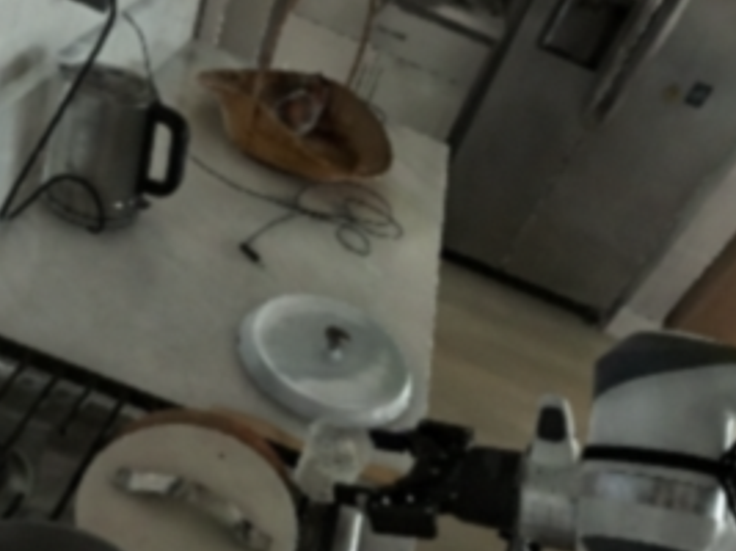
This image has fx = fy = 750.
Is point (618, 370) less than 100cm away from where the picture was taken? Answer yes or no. Yes
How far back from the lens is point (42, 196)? Close to 103.9cm.
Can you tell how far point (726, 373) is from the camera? Roughly 51.4cm from the viewpoint.
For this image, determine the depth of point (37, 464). 70.9cm.
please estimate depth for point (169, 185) 103.1cm from the camera.
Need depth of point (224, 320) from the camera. That's 98.5cm.
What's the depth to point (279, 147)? Roughly 133.9cm.
